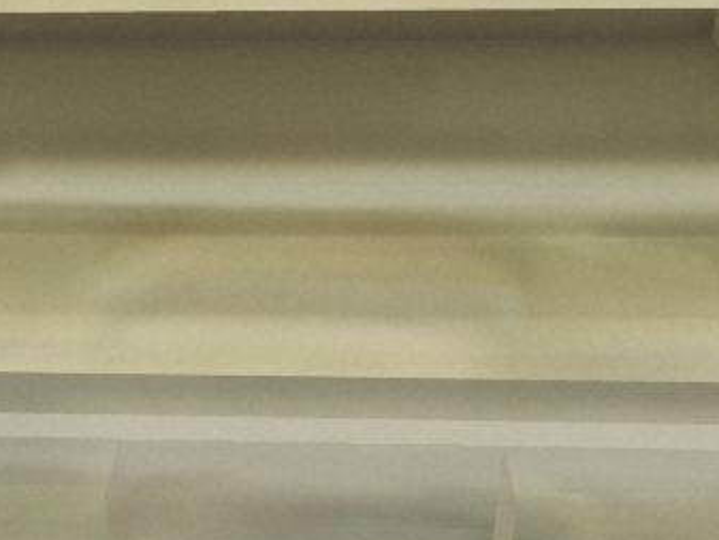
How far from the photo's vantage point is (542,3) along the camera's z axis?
146mm

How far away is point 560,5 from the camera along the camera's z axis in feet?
0.48

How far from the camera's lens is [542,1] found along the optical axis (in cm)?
14.5

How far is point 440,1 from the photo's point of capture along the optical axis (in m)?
0.14

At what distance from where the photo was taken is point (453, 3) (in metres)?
0.14

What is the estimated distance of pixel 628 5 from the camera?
5.75 inches

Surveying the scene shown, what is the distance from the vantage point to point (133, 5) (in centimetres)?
14.4

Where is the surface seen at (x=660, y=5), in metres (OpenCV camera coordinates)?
(0.040, -0.035, 0.146)

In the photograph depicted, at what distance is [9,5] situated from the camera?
143 millimetres

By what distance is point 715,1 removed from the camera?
0.479ft
